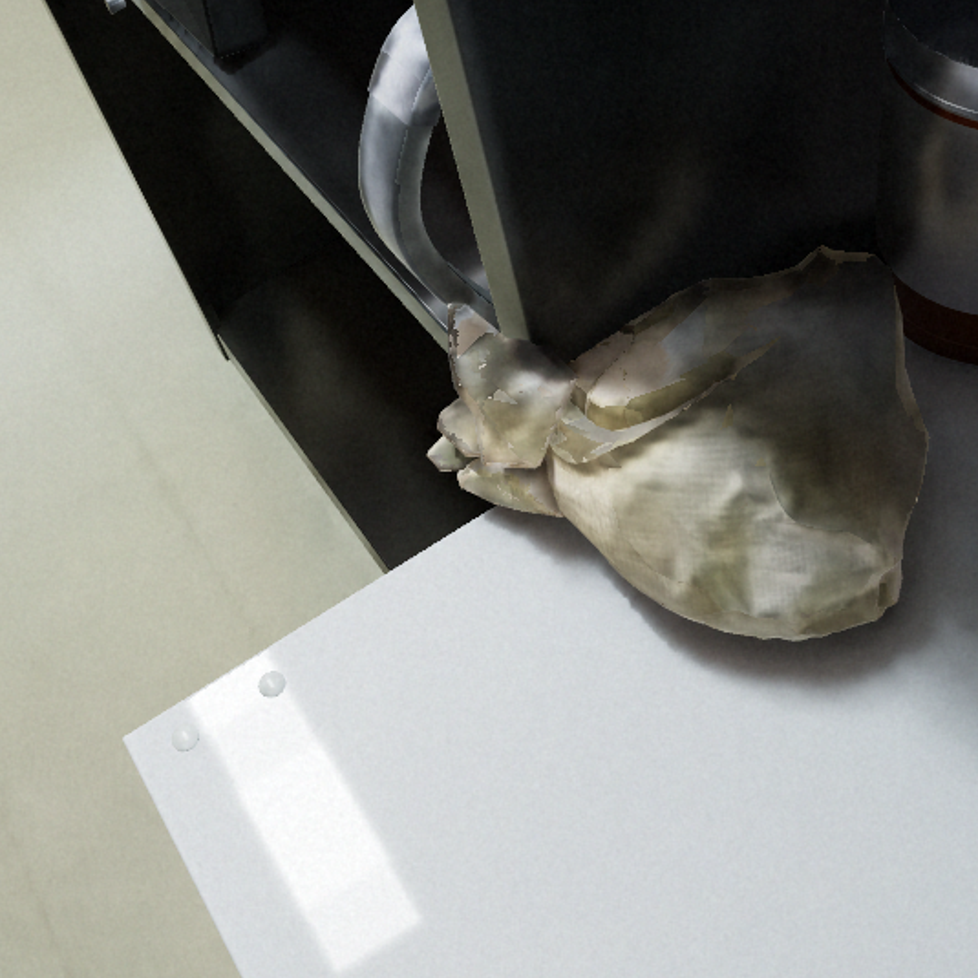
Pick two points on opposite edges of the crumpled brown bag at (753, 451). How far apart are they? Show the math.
Real size: about 15.2 cm
Endpoints: (478, 495), (924, 424)
Apparent size = sqrt((924 - 478)^2 + (495 - 424)^2) = 452 px
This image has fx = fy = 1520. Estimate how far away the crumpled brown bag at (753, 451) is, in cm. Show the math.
Distance = focal length * real size / apparent size = 1520 * 15.2 / 452 = 51.1 cm
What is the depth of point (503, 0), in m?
0.434
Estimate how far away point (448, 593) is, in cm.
55.5
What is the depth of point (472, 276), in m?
0.790
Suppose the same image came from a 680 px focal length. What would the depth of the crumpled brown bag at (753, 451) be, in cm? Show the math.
Distance = focal length * real size / apparent size = 680 * 15.2 / 452 = 22.9 cm
